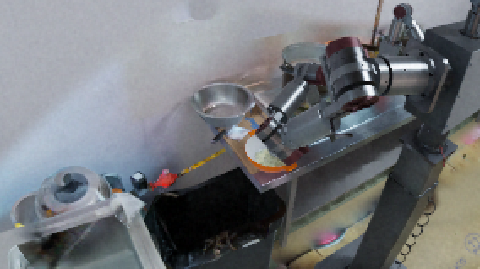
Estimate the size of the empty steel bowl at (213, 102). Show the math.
Physical size ≈ 25.9 cm
Edge pixels: (193, 105), (253, 105)
Size in the image = 253 − 193 = 60 px
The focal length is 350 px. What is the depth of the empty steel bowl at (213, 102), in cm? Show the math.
Distance = focal length × physical size ÷ size in the image = 350 × 25.9 ÷ 60 = 151.1 cm
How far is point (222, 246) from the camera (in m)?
1.233
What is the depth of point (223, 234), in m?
1.290
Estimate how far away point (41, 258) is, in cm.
91.2
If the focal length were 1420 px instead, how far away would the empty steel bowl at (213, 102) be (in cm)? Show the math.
Distance = focal length × physical size ÷ size in the image = 1420 × 25.9 ÷ 60 = 613.0 cm
